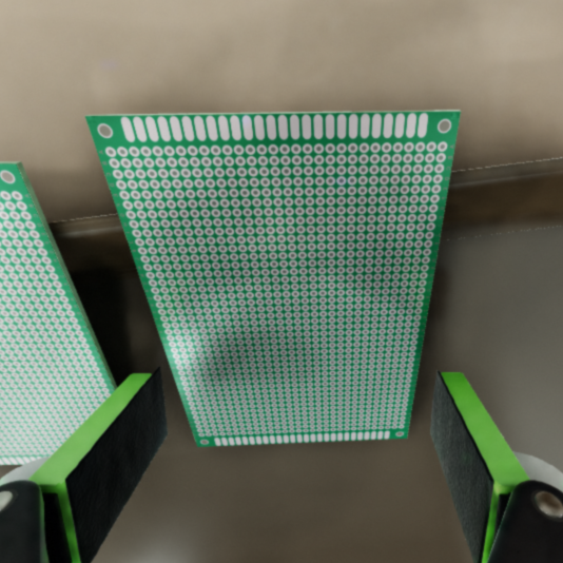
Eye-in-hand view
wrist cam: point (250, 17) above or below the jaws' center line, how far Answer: I'd say 0.117m up.
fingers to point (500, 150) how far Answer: Close to 0.103m.
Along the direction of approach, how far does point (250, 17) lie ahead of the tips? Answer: 0.011m forward.
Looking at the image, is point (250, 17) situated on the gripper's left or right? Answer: Left!
